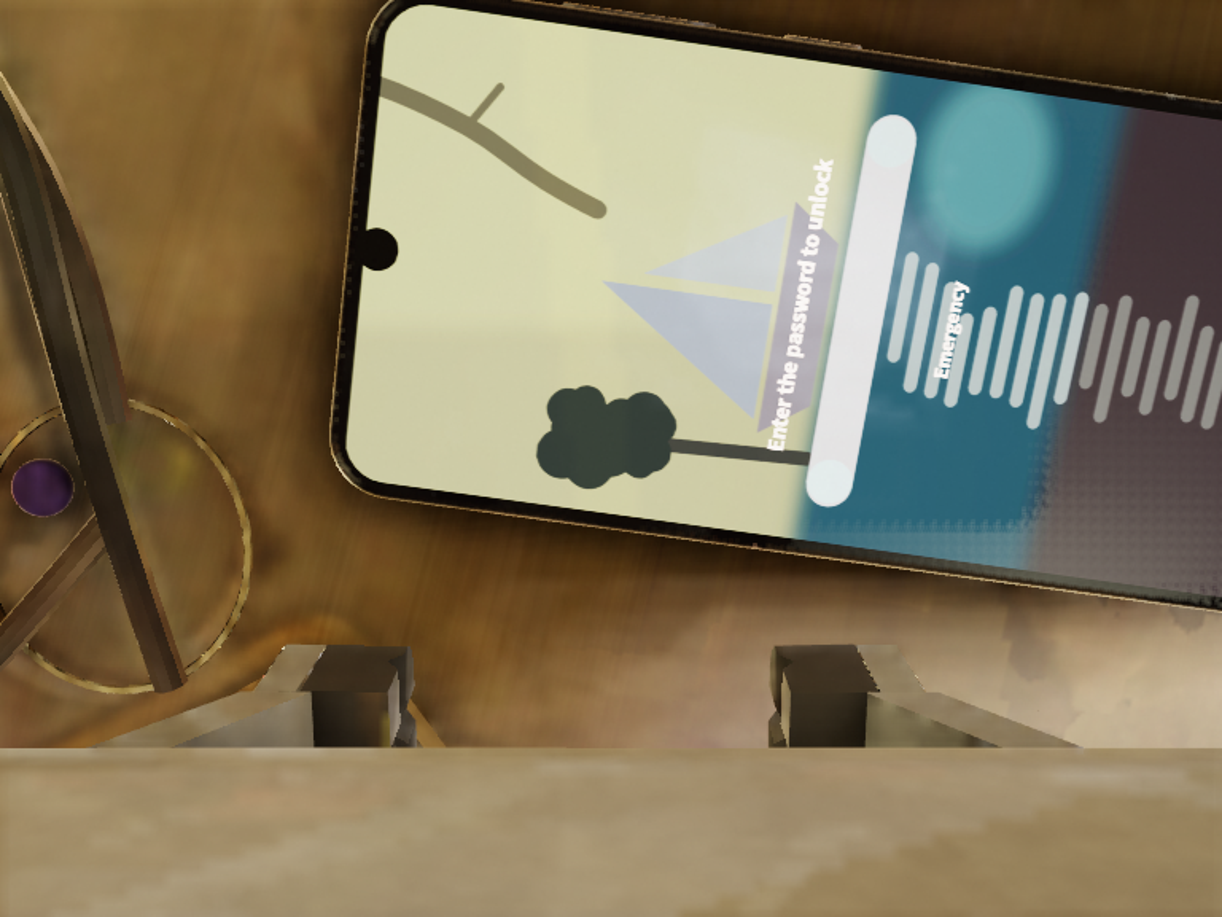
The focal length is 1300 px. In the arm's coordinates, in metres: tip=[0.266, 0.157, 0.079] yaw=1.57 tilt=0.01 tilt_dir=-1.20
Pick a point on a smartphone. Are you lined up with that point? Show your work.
Smartphone: pixel (603, 346)
Where the gripper would land: (598, 568)
Gap right in the image: about 0.001 m
Gap up in the image: about 0.038 m
Image right, in the arm's axes = (cos(yaw), sin(yaw)) = (cos(1.57), sin(1.57)) = (0.001, 1.000)
Image up, in the arm's axes = (-sin(yaw), cos(yaw)) = (-1.000, 0.001)
Move = gap right * image right + gap up * image up = 0.001 * (0.001, 1.000) + 0.038 * (-1.000, 0.001) = (-0.038, 0.001) m
New position = tip + move = (0.266, 0.157) + (-0.038, 0.001) = (0.228, 0.158) m
Length of the move = sqrt((-0.038)^2 + 0.001^2) = 0.038 m
Lined up (within 0.02 m)? 0.038 >= 0.02, so no
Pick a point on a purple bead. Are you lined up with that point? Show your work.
Purple bead: pixel (38, 494)
Where the gripper would land: (598, 568)
Gap right in the image: about -0.087 m
Gap up in the image: about 0.013 m
Image right, in the arm's axes = (cos(yaw), sin(yaw)) = (cos(1.57), sin(1.57)) = (0.001, 1.000)
Image up, in the arm's axes = (-sin(yaw), cos(yaw)) = (-1.000, 0.001)
Move = gap right * image right + gap up * image up = -0.087 * (0.001, 1.000) + 0.013 * (-1.000, 0.001) = (-0.013, -0.087) m
New position = tip + move = (0.266, 0.157) + (-0.013, -0.087) = (0.253, 0.070) m
Length of the move = sqrt((-0.013)^2 + (-0.087)^2) = 0.088 m
Lined up (within 0.02 m)? 0.088 >= 0.02, so no
